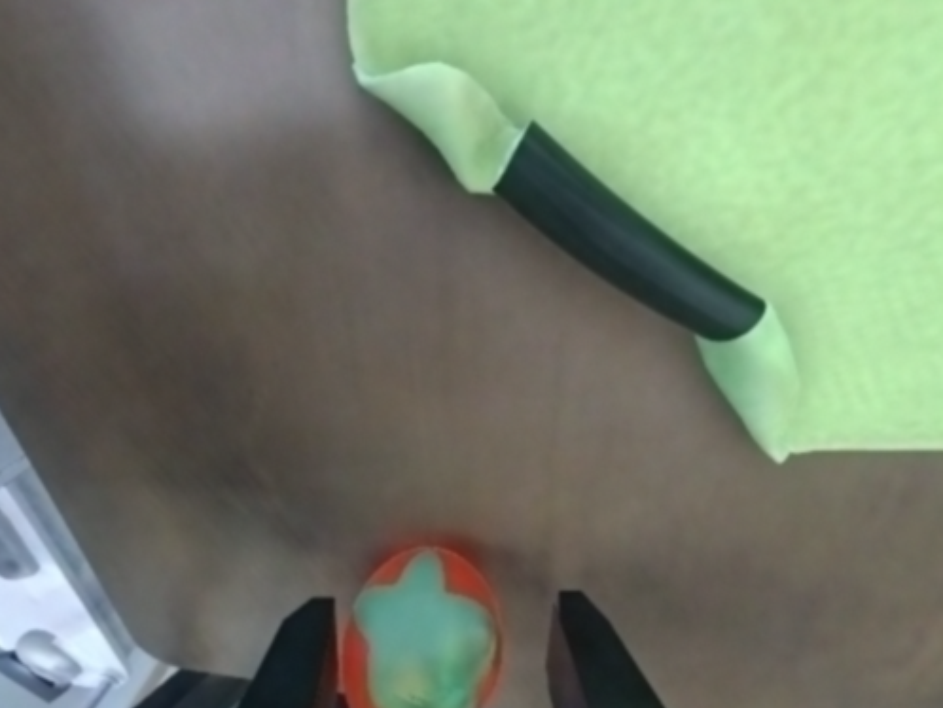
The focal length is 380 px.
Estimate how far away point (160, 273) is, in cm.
8.8
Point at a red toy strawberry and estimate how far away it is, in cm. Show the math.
Pixel: (447, 614)
Edge pixels: (343, 653), (501, 653)
Size in the image = 501 - 343 = 158 px
Real size ≈ 3.7 cm
Depth = focal length * real size / size in the image = 380 * 3.7 / 158 = 8.9 cm
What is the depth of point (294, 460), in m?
0.106
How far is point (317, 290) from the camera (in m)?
0.084
